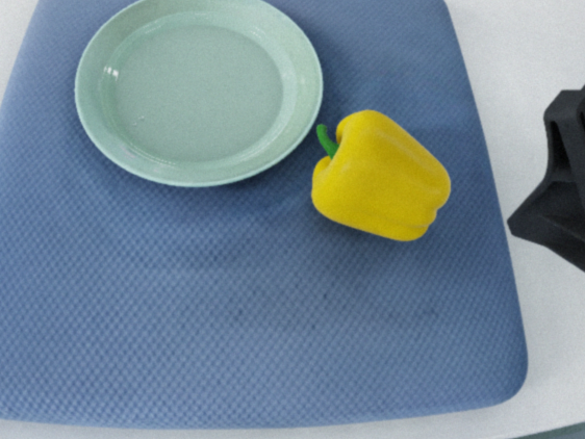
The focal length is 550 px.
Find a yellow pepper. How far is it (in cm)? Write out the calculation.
Location: (366, 190)
Edges: (362, 230), (394, 122)
Apparent size = √((394 - 362)² + (230 - 122)²) = 113 px
True size ≈ 7.7 cm
Depth = focal length · true size / apparent size = 550 · 7.7 / 113 = 37.5 cm
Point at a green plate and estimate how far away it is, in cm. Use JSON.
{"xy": [185, 98], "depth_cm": 42.3}
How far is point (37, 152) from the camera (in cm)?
37.3
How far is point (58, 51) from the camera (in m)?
0.418
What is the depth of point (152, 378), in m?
0.325
